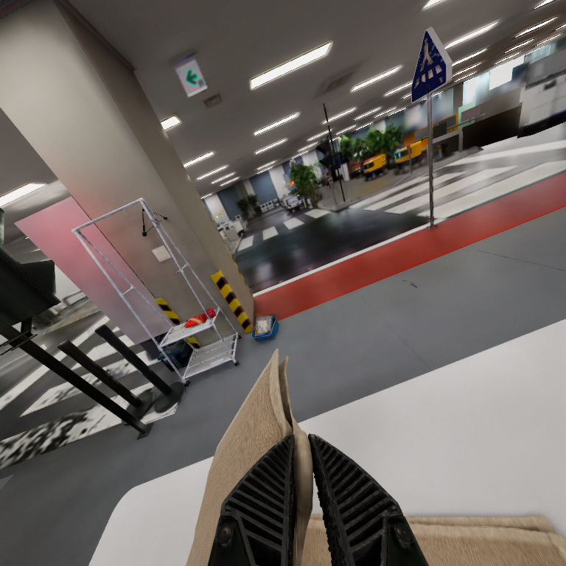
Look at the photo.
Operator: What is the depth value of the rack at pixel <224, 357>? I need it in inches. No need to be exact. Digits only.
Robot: 73
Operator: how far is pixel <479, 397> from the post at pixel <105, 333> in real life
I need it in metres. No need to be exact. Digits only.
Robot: 2.06
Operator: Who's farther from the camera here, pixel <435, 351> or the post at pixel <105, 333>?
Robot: post at pixel <105, 333>
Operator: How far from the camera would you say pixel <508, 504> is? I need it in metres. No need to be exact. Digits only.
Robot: 0.26
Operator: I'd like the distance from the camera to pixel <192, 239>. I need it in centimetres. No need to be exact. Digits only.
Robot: 170
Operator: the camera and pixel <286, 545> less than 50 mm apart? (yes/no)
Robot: no
